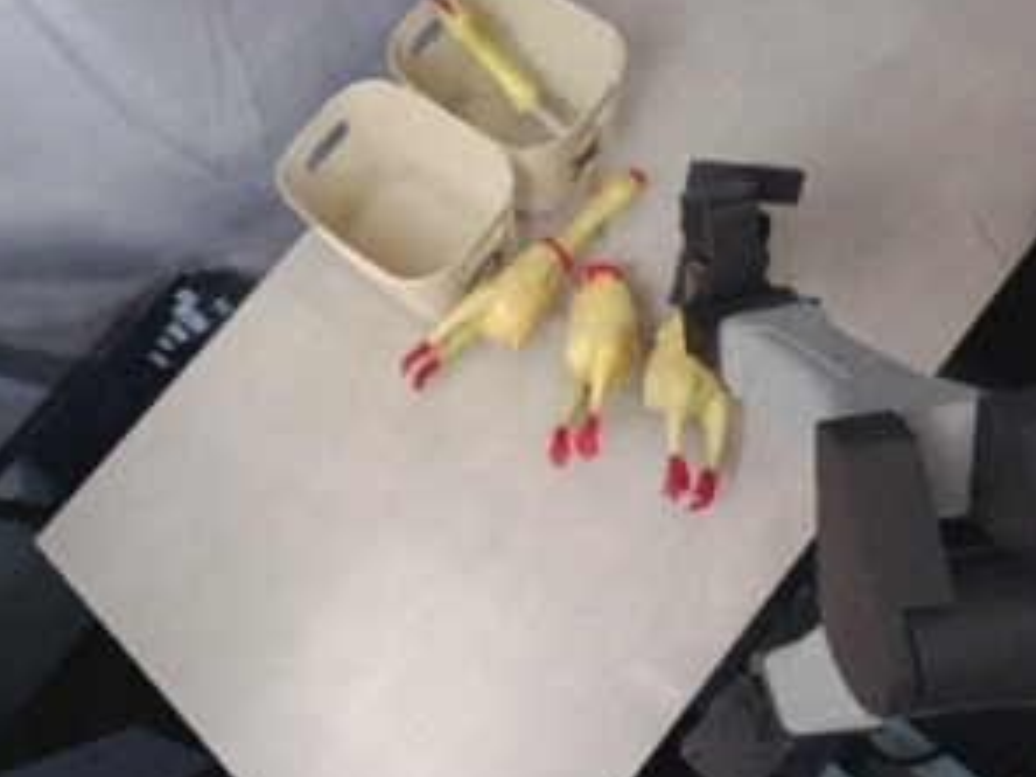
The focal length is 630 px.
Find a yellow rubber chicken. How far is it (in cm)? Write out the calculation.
Location: (677, 390)
Opposite edges: (648, 409), (731, 409)
Apparent span = 731 − 648 = 83 px
Actual span ≈ 8.4 cm
Depth = focal length × actual span / apparent span = 630 × 8.4 / 83 = 63.8 cm
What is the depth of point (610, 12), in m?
0.838
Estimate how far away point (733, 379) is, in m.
0.431
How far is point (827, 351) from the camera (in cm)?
34.1
